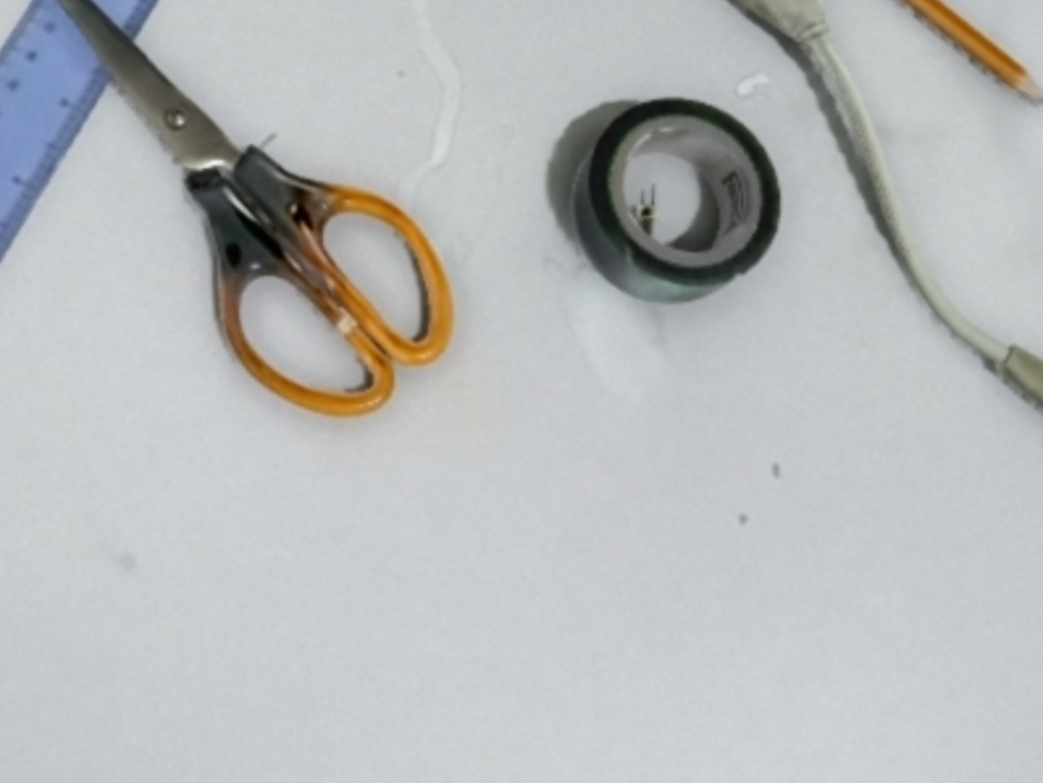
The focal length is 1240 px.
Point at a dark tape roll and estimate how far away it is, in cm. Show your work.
Location: (681, 122)
Edges: (602, 275), (748, 129)
Size in the image = sqrt((748 - 602)**2 + (275 - 129)**2) = 206 px
Physical size ~ 6.1 cm
Distance from the camera = focal length * physical size / size in the image = 1240 * 6.1 / 206 = 36.7 cm
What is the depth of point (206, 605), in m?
0.316
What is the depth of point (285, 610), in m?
0.319
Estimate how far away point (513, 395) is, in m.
0.347
